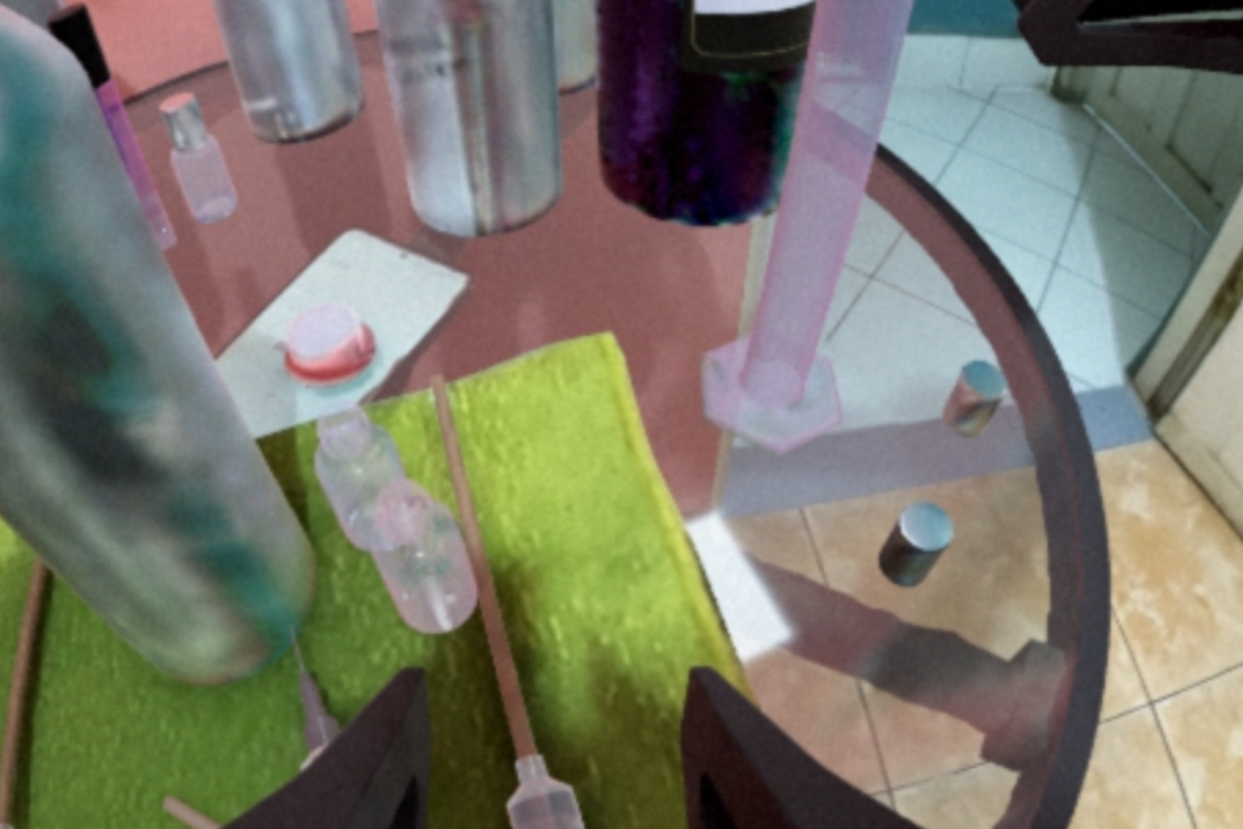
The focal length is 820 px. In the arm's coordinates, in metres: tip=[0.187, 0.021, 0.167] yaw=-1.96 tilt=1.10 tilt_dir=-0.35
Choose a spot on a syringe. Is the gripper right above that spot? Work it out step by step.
Syringe: pixel (555, 822)
Where the gripper would land: (572, 818)
Gap right in the image ≈ -0.004 m
Gap up in the image ≈ -0.001 m
Image right, in the arm's axes = (cos(yaw), sin(yaw)) = (cos(-1.96), sin(-1.96)) = (-0.379, -0.925)
Image up, in the arm's axes = (-sin(yaw), cos(yaw)) = (0.925, -0.379)
Move = gap right × image right + gap up × image up = -0.004 × (-0.379, -0.925) + (-0.001) × (0.925, -0.379) = (0.001, 0.004) m
Goal = tip + move = (0.187, 0.021) + (0.001, 0.004) = (0.188, 0.025) m
Distance to move = √(0.001² + 0.004²) = 0.004 m
Lined up (within 0.02 m)? 0.004 < 0.02, so yes
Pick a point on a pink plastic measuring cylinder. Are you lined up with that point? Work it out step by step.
Pink plastic measuring cylinder: pixel (847, 78)
Where the gripper would land: (572, 818)
Gap right in the image ≈ 0.067 m
Gap up in the image ≈ 0.124 m
Image right, in the arm's axes = (cos(yaw), sin(yaw)) = (cos(-1.96), sin(-1.96)) = (-0.379, -0.925)
Image up, in the arm's axes = (-sin(yaw), cos(yaw)) = (0.925, -0.379)
Move = gap right × image right + gap up × image up = 0.067 × (-0.379, -0.925) + 0.124 × (0.925, -0.379) = (0.089, -0.109) m
Goal = tip + move = (0.187, 0.021) + (0.089, -0.109) = (0.276, -0.088) m
Distance to move = √(0.089² + (-0.109)²) = 0.141 m
Lined up (within 0.02 m)? 0.141 ≥ 0.02, so no
